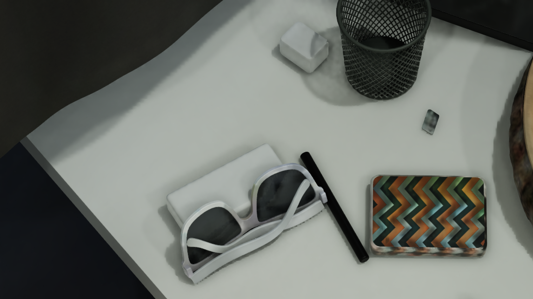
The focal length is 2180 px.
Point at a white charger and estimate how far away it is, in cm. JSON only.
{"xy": [313, 47], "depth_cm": 206.6}
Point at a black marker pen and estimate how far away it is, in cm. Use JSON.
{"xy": [309, 166], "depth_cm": 203.1}
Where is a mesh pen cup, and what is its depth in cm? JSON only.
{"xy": [381, 74], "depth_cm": 202.2}
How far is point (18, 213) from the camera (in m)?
2.287
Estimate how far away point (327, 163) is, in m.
2.043
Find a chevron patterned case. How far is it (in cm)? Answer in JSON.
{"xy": [431, 207], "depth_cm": 200.2}
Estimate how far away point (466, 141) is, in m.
2.052
